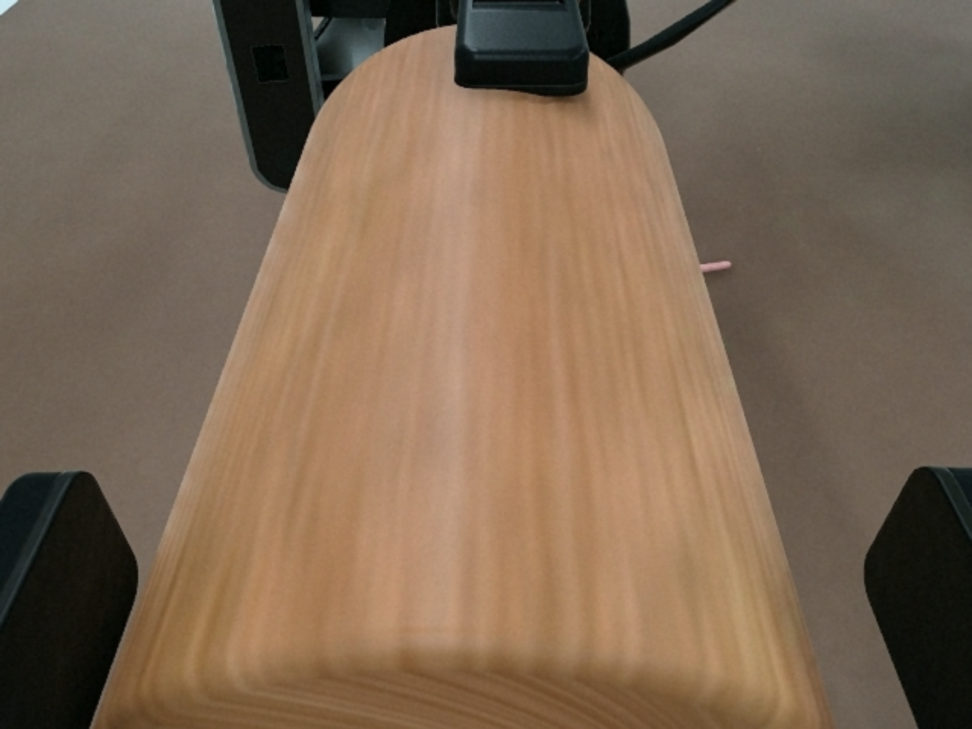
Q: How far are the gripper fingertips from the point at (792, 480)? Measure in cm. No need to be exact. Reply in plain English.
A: Approximately 31cm.
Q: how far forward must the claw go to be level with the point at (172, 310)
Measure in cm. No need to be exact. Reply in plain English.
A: That'd be 29cm.
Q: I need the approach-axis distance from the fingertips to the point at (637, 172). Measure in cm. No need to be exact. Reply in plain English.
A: 5cm from the fingertips.
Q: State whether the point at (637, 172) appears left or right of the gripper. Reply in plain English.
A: I'm going with right.
